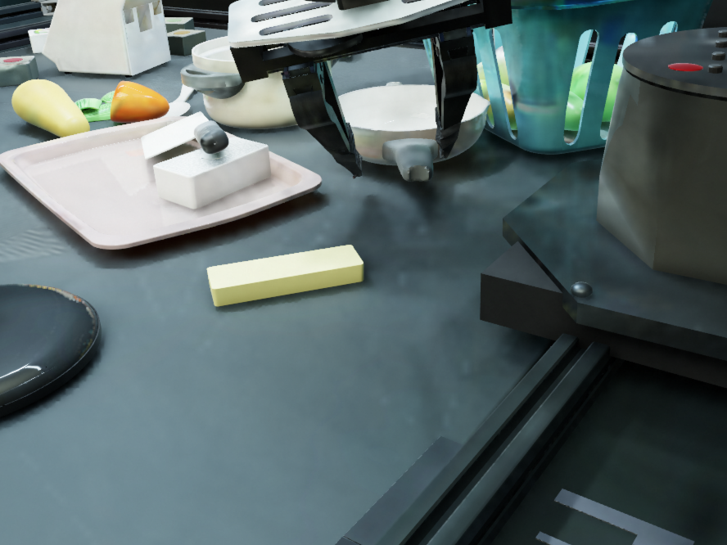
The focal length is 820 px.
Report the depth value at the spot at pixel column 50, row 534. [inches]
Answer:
10.5 inches, roughly.
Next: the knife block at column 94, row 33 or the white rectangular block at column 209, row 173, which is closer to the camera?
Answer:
The nearer one is the white rectangular block.
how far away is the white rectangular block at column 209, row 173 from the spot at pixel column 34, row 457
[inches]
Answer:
About 9.4 inches, straight-line.
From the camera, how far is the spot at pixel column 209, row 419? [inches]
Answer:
Close to 12.5 inches.
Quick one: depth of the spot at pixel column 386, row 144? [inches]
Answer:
20.8 inches.
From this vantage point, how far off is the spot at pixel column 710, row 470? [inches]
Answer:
Roughly 11.0 inches from the viewpoint.
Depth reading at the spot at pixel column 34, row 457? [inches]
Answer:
I'd say 11.9 inches.
